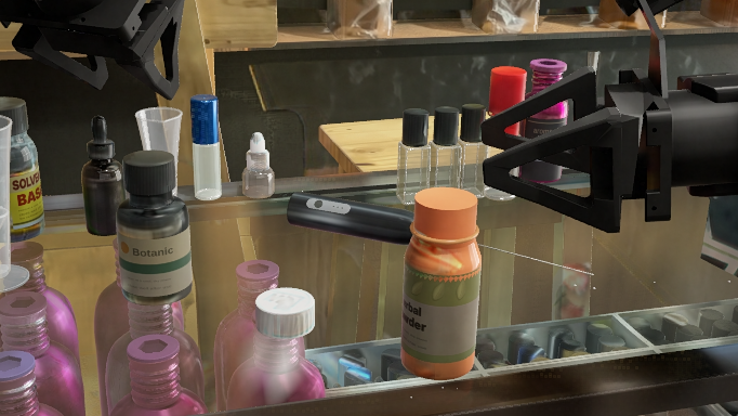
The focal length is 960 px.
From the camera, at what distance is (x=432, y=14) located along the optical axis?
1.873m

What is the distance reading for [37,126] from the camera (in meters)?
1.751

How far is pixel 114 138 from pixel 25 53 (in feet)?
3.813

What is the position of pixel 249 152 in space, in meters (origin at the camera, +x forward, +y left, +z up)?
(0.894, 0.111, 0.052)

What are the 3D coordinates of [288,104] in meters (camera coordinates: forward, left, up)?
(1.863, 0.156, 0.200)

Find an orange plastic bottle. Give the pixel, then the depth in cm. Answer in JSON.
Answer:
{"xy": [443, 257], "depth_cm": 58.4}

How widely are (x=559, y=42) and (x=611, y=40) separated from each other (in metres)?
0.119

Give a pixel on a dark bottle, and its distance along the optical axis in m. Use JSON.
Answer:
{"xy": [157, 246], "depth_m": 0.682}

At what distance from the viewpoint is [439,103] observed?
1947 mm

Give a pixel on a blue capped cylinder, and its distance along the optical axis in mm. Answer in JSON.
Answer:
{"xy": [206, 186], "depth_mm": 887}

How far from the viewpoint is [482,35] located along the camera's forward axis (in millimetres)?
1797

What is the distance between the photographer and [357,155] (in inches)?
47.12

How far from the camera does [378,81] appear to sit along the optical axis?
189.4 cm

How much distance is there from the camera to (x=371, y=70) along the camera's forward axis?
1883 mm

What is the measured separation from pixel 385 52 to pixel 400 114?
13.2 centimetres

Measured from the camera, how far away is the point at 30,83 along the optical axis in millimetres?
1721

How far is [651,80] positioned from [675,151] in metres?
0.049

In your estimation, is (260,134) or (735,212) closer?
(735,212)

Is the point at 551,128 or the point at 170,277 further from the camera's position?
the point at 551,128

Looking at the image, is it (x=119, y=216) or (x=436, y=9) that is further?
(x=436, y=9)
